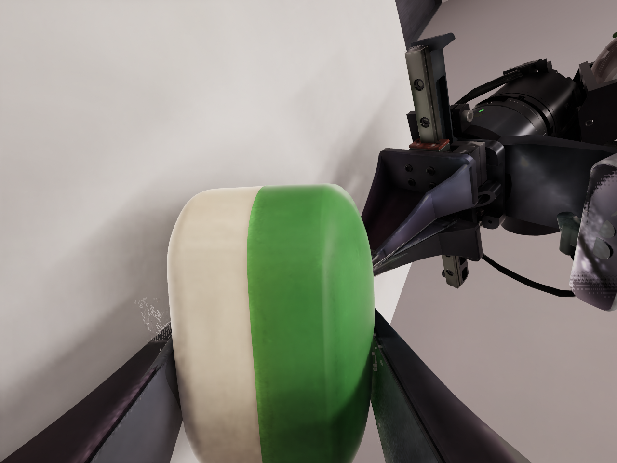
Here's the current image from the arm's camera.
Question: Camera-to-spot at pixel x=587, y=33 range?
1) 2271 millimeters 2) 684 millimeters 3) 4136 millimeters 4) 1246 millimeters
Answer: 4

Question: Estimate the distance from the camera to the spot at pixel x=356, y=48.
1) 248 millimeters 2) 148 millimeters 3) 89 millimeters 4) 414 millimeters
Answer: 1

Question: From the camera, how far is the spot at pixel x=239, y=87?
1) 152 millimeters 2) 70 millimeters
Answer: 1

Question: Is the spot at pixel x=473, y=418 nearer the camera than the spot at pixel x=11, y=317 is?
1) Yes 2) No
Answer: 1

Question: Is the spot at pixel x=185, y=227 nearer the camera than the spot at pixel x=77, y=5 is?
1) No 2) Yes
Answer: 2

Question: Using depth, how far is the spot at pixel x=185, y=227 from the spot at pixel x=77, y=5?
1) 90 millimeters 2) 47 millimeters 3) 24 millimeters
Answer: 1

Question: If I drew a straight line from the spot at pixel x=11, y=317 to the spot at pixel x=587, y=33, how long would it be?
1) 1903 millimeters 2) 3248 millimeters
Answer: 1

